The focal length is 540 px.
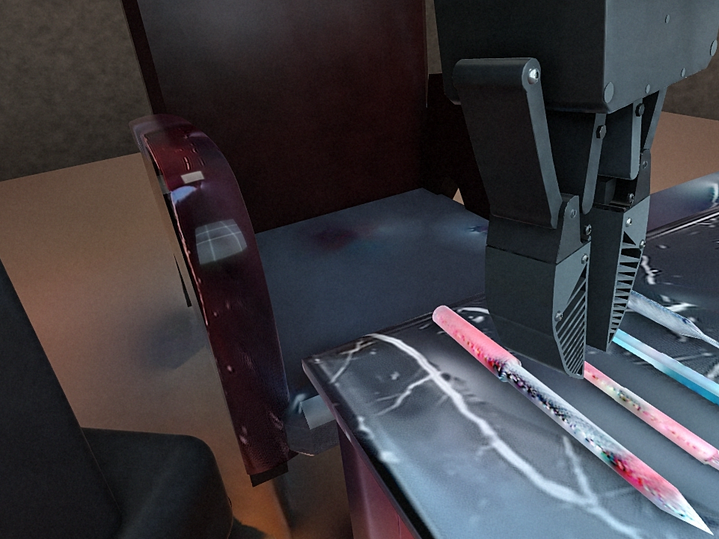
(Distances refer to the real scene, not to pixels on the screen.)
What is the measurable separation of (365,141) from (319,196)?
14.1 centimetres

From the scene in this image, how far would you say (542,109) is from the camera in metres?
0.146

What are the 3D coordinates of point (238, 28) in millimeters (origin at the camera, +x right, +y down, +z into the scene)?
(-200, -399, 889)

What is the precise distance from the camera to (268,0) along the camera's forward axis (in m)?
0.894

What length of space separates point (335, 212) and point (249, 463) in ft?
1.874

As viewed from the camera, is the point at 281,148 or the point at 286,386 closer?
the point at 286,386

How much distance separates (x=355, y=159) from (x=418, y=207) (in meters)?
0.160

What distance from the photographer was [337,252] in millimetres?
916

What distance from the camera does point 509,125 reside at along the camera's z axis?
15.1 cm

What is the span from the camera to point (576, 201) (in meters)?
0.169

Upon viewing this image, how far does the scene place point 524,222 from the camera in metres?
0.176

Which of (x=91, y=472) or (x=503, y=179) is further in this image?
(x=91, y=472)

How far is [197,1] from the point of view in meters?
0.849

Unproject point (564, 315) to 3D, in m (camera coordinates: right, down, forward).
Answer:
(0.071, 0.016, 0.188)

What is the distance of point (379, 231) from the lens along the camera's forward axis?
97.3cm

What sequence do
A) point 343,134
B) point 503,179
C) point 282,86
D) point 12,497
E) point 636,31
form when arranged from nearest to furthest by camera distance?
point 636,31 < point 503,179 < point 12,497 < point 282,86 < point 343,134

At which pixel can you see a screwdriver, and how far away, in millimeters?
(691, 330), 291 millimeters

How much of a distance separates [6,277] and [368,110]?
0.729 meters
